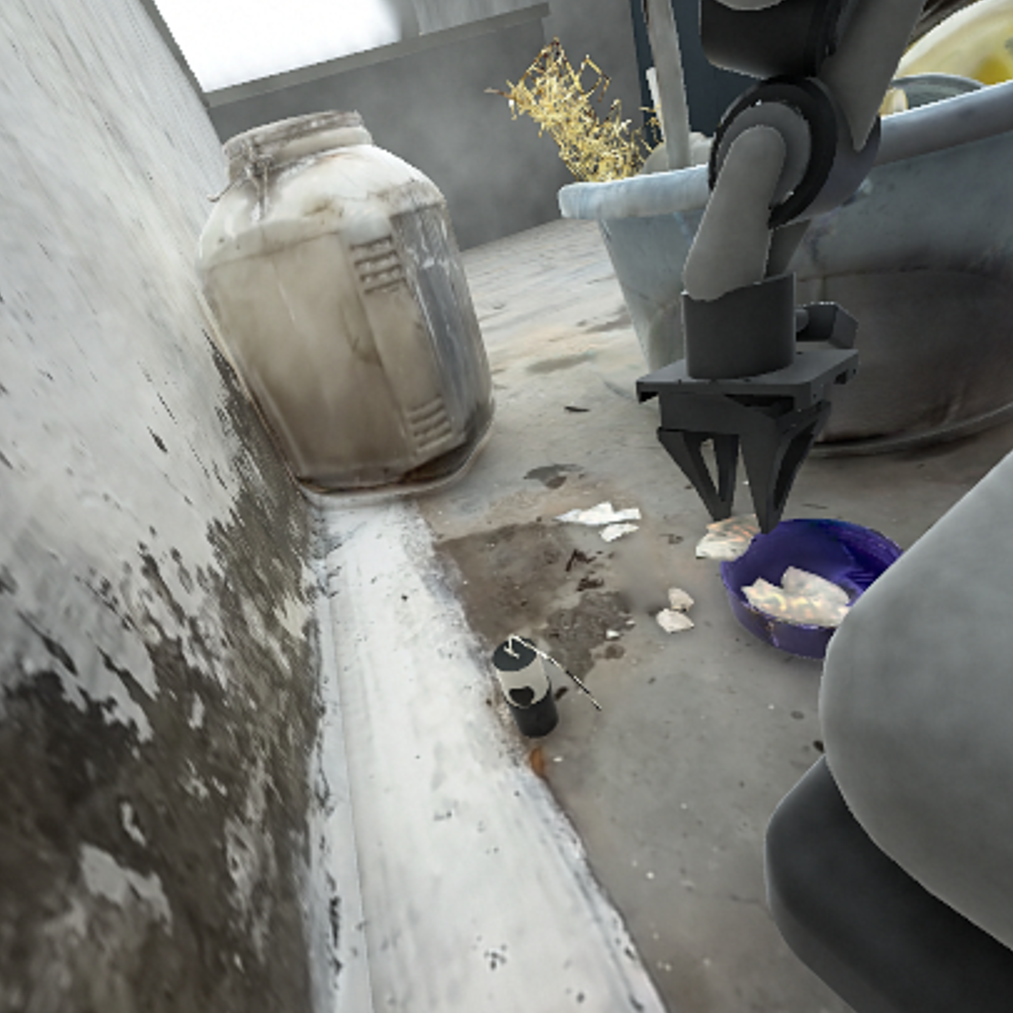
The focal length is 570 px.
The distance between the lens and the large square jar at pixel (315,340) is 57.7 centimetres.
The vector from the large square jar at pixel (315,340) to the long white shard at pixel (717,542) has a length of 44.7 centimetres.
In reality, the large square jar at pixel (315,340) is 27.4 centimetres wide.
